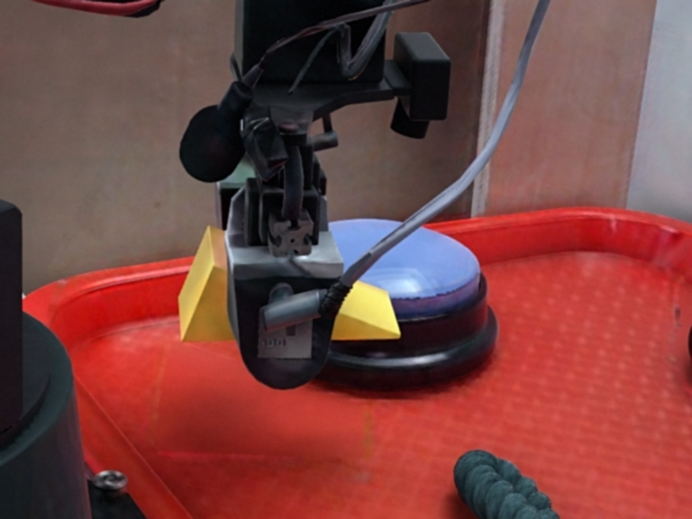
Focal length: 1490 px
Q: Estimate how far from the lens the surface at (446, 5) is.
A: Around 0.620 meters
Q: Can you tell me whether the surface at (339, 489) or the surface at (545, 119) is closer to the camera?
A: The surface at (339, 489)
Q: Determine the additional camera distance of the surface at (586, 105) over the surface at (178, 368).
A: Around 0.132 meters
Q: distance from camera to the surface at (687, 147)?
A: Around 0.635 meters
Q: How long would a straight line from the surface at (545, 119) to the surface at (339, 489) be?
A: Around 0.246 meters
Q: I want to know how far the surface at (224, 68) is from the camera.
A: Around 0.585 meters
